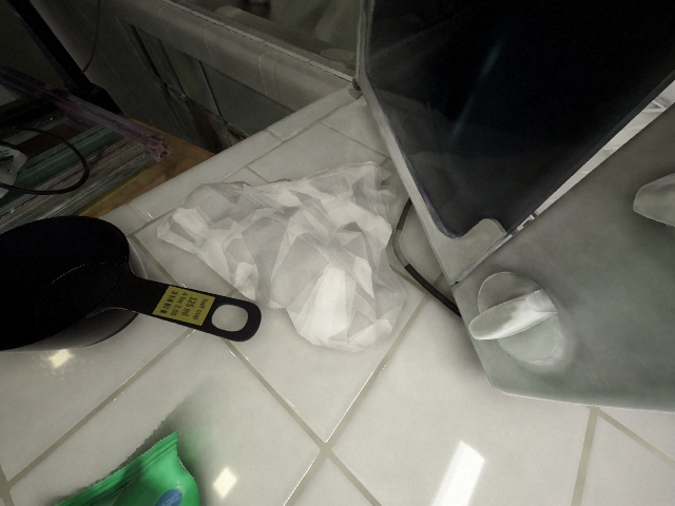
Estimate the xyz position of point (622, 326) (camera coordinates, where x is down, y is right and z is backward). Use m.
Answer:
(0.021, 0.081, -0.066)

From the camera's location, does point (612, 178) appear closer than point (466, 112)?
Yes

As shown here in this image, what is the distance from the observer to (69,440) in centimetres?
12.4

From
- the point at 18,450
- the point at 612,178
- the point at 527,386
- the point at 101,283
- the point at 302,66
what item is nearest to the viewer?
the point at 612,178

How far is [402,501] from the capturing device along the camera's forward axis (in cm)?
11.6

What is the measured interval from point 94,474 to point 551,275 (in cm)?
22.8

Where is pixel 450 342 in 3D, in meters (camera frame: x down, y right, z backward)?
(0.060, 0.076, -0.157)

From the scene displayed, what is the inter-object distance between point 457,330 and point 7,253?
0.292 meters

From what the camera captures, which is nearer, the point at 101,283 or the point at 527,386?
the point at 527,386

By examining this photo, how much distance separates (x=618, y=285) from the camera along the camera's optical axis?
0.217 feet

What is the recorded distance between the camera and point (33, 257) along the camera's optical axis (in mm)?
153

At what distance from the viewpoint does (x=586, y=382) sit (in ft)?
0.250

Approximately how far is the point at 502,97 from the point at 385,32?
0.168 m

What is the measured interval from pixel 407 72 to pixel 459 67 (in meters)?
0.066

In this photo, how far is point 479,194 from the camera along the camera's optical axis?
4.56 inches

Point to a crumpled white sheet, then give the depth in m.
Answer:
(328, 233), 0.174 m

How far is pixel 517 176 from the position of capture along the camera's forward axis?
94 mm

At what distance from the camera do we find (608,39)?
2.46 inches
